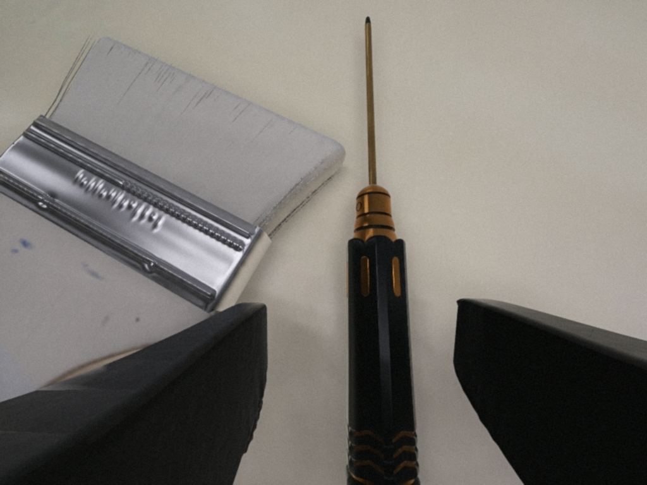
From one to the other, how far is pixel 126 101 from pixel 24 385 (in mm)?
90

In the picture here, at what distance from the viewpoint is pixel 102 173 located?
8.6 centimetres

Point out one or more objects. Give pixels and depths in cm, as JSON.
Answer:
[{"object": "black screwdriver", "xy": [371, 390], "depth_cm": 6.9}]

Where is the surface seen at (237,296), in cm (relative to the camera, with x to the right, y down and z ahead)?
(-2.8, 1.8, 8.8)

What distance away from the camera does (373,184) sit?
9.0cm

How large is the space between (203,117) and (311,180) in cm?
4.3

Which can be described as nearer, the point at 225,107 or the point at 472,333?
the point at 472,333

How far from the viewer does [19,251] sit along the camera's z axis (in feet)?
0.26

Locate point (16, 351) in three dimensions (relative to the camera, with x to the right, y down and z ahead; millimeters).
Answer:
(-83, 29, 73)

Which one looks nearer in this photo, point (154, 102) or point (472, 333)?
point (472, 333)

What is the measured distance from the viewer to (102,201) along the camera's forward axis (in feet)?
0.28

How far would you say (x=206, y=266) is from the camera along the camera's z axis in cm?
7.9

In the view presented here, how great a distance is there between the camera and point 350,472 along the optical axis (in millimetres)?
68

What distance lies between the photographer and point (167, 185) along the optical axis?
0.282ft

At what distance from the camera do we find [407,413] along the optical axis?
6.9 cm

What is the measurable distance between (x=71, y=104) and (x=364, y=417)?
13.7 centimetres

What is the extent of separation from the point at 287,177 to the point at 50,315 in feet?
0.25
